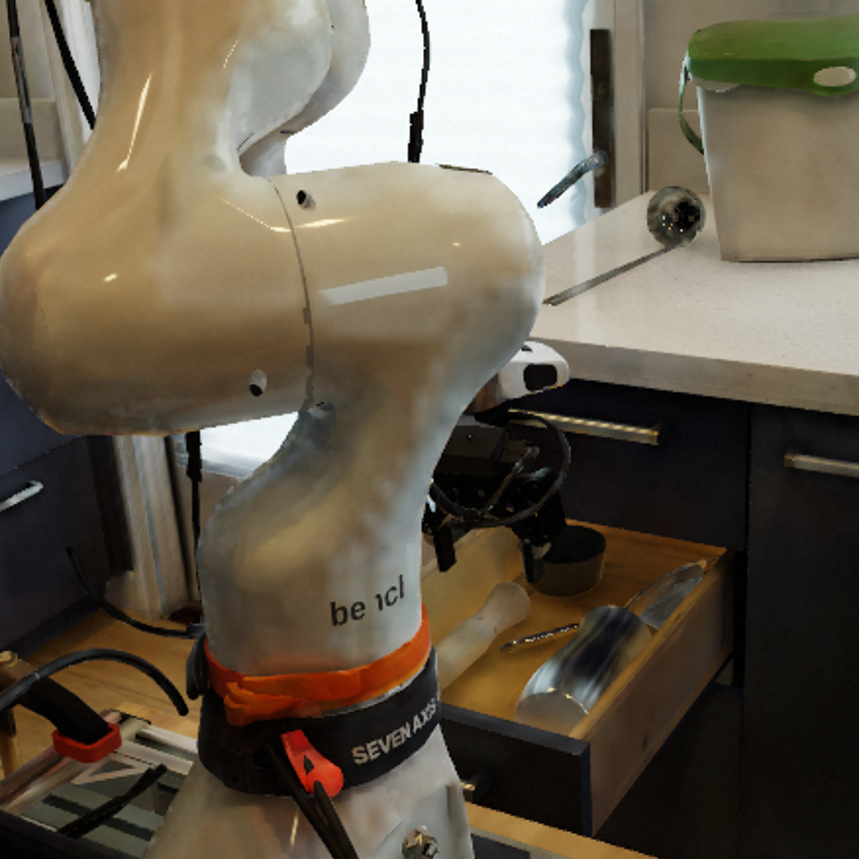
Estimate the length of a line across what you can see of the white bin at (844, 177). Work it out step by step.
Actual size ≈ 25.6 cm
Edge pixels: (821, 18), (821, 260)
Size in pixels = 260 - 18 = 242 px
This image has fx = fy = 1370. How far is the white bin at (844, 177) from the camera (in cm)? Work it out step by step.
Depth = focal length · actual size / size in pixels = 1370 · 25.6 / 242 = 144.9 cm
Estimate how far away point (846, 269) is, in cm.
142.2
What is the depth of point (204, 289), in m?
0.57
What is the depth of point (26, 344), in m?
0.57
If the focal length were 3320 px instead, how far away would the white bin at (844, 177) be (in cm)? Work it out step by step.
Depth = focal length · actual size / size in pixels = 3320 · 25.6 / 242 = 351.2 cm
